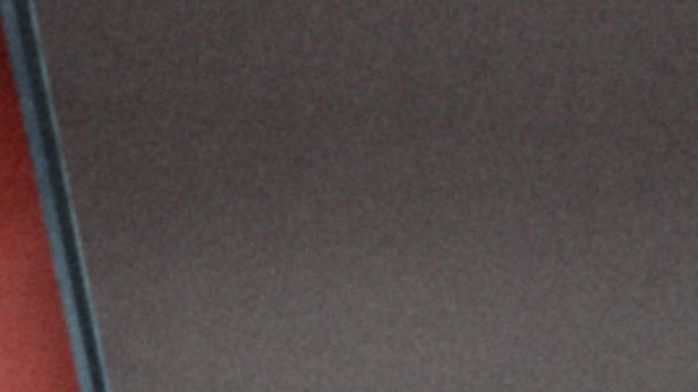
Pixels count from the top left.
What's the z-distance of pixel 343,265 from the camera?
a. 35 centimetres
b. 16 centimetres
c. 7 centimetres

c.

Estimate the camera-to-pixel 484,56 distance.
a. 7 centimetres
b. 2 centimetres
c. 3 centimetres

a.

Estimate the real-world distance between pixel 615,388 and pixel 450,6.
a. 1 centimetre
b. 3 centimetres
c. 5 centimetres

b.

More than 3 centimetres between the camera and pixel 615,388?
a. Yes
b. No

a.

